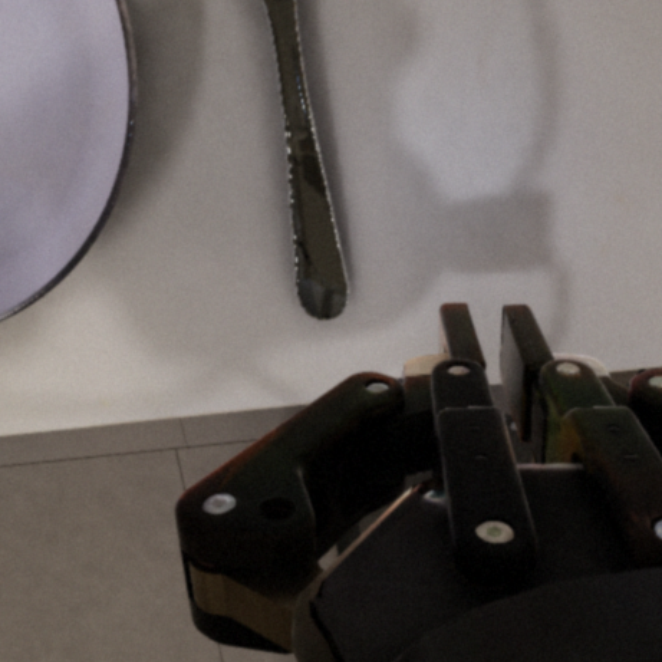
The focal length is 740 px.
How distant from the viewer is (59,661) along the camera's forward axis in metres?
1.043

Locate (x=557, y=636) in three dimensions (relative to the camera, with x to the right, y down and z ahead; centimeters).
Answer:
(2.1, 2.9, 7.0)

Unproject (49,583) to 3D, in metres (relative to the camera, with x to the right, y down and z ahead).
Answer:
(-0.382, 0.343, 0.998)

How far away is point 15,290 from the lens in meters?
0.256

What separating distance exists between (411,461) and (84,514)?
89.4 centimetres

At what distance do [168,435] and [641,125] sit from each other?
0.755 metres

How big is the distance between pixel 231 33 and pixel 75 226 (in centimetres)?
8.6

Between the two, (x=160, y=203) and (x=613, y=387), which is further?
(x=160, y=203)

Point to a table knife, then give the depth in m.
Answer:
(310, 203), 0.265 m

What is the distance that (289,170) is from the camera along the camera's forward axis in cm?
26.0

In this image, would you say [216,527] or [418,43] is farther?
[418,43]

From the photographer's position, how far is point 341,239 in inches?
10.97

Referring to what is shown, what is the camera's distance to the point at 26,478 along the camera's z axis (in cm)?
94.5

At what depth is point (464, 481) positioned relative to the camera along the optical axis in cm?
11.9

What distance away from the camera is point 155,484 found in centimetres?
94.3

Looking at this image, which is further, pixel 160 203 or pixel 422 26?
pixel 160 203

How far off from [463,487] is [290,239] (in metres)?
0.175

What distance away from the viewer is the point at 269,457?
0.443 feet
